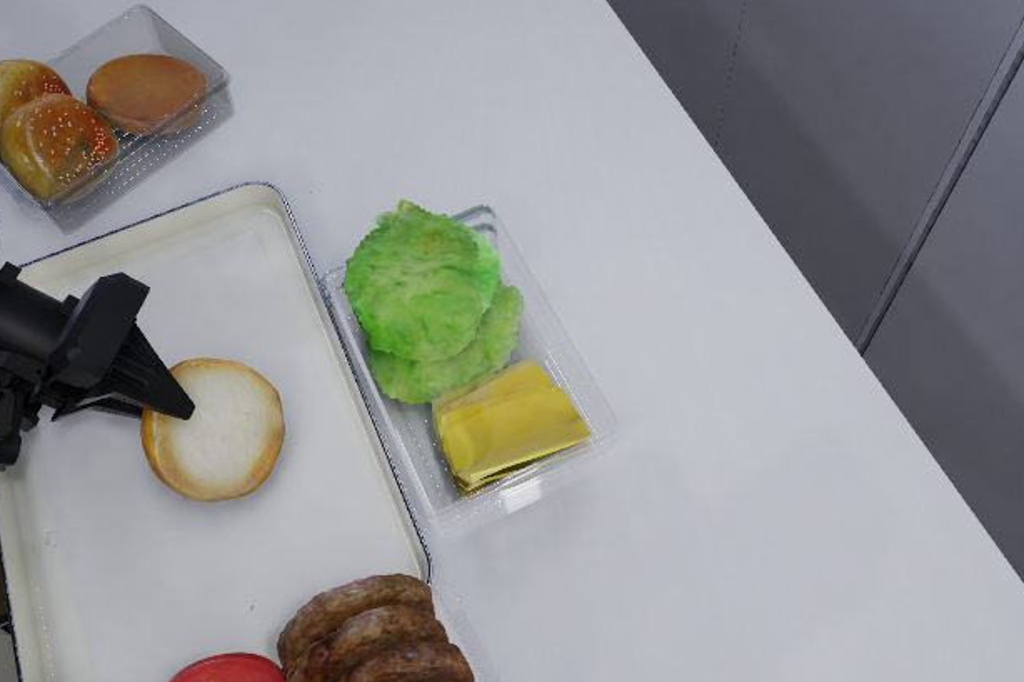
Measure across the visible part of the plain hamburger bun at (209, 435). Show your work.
True span ≈ 9.5 cm
Opposite edges: (180, 494), (244, 365)
Span in the image = sqrt((244 - 180)^2 + (494 - 365)^2) = 144 px
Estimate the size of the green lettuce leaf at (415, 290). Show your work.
True span ≈ 10.0 cm
Opposite edges: (371, 335), (471, 235)
Span in the image = sqrt((471 - 371)^2 + (335 - 235)^2) = 141 px
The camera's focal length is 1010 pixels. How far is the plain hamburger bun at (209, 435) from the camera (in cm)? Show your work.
Depth = focal length * true span / span in the image = 1010 * 9.5 / 144 = 66.6 cm
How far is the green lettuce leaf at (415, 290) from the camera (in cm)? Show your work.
Depth = focal length * true span / span in the image = 1010 * 10.0 / 141 = 71.6 cm
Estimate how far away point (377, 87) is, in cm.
90.0
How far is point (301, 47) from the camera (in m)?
0.934
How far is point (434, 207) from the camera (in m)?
0.823
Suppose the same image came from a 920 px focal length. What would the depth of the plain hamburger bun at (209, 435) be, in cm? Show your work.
Depth = focal length * true span / span in the image = 920 * 9.5 / 144 = 60.7 cm
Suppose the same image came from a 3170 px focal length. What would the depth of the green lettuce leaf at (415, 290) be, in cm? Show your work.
Depth = focal length * true span / span in the image = 3170 * 10.0 / 141 = 224.8 cm
